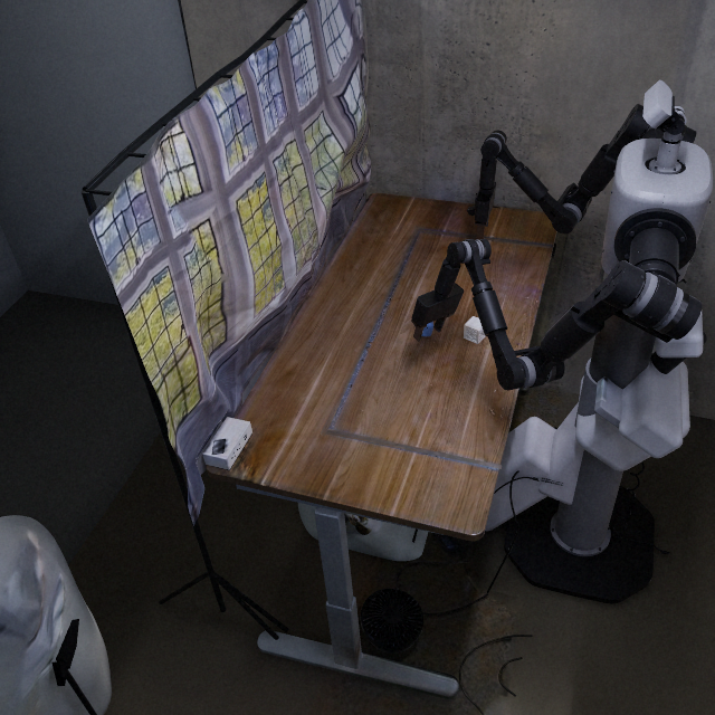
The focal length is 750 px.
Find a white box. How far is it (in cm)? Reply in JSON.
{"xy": [229, 446], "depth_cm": 195.4}
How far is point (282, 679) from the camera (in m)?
2.425
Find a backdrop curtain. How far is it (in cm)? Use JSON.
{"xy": [286, 120], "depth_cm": 208.0}
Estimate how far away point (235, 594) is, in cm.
237.2
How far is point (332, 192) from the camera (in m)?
2.327
